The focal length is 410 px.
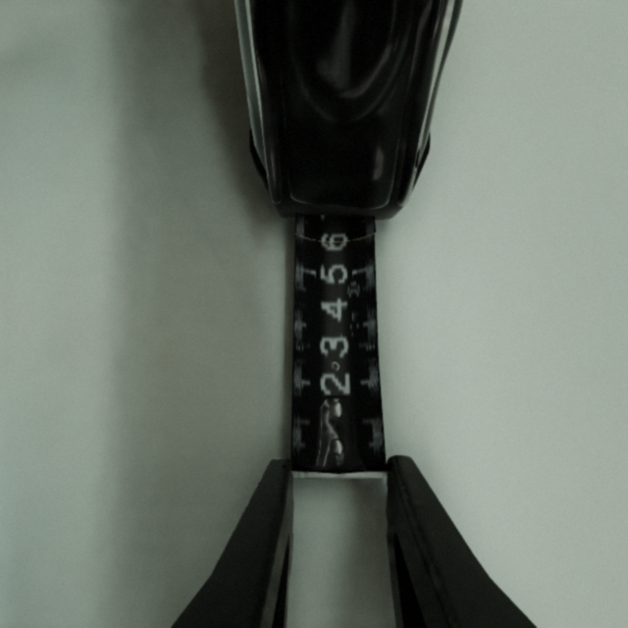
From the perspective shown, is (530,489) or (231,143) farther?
(231,143)

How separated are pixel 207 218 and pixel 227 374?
49 mm

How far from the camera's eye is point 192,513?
0.109 meters

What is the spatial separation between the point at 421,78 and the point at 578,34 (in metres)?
0.105

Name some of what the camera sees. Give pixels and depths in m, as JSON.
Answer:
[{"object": "black boxy gadget", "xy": [372, 65], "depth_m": 0.071}]

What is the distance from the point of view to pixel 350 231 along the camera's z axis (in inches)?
4.49

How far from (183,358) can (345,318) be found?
0.049 m

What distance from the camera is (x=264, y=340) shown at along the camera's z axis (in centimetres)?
11.9

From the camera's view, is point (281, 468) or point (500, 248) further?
point (500, 248)

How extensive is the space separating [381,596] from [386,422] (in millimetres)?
43

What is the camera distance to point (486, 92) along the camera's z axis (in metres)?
0.135

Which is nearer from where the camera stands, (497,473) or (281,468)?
(281,468)

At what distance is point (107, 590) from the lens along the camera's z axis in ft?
0.347

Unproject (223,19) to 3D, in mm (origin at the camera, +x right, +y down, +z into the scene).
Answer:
(-32, -103, 143)

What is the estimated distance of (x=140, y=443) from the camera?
11.3cm

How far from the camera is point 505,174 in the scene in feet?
0.421

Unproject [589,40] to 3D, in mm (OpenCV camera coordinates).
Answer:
(93, -92, 138)

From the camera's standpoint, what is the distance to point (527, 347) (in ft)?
0.383
